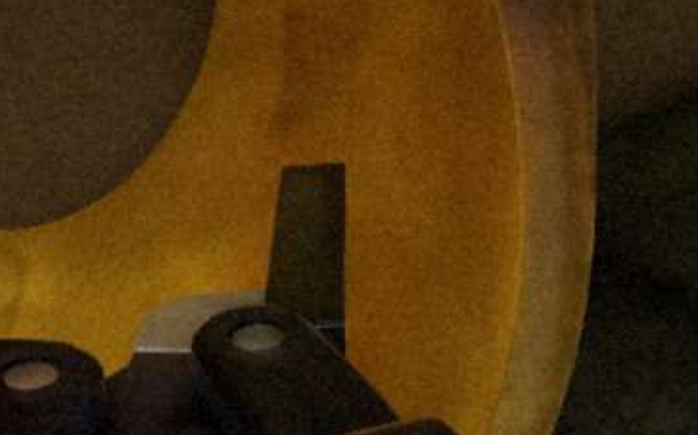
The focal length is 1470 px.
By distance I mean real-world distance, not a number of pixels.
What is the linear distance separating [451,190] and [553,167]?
81 millimetres

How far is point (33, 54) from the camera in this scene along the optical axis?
30.8 cm

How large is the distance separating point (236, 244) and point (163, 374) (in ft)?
0.563

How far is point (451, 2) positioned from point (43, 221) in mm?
127

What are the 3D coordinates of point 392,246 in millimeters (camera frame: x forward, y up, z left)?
(260, -5, -8)

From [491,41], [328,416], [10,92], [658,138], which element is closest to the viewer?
[328,416]

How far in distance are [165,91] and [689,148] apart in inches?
4.22

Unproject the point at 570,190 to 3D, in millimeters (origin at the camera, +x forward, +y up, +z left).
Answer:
(162, 3, -24)

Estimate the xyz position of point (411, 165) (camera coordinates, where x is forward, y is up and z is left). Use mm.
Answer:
(257, 9, -11)

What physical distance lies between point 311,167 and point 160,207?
15.6 centimetres

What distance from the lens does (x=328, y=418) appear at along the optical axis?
11.1 centimetres

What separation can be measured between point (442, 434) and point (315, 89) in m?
0.186

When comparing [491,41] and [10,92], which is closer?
[491,41]

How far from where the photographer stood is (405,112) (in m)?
0.258

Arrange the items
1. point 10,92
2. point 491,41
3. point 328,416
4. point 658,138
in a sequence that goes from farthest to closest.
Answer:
1. point 10,92
2. point 658,138
3. point 491,41
4. point 328,416

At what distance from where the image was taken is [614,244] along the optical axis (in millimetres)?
297

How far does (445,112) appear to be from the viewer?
0.801 feet

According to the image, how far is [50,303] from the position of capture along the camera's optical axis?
32.1 cm

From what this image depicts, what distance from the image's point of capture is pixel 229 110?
0.989ft

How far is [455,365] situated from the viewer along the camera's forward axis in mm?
225

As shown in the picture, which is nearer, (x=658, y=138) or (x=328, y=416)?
(x=328, y=416)

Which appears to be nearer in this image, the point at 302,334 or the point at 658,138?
the point at 302,334

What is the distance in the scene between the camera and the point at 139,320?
0.310 metres
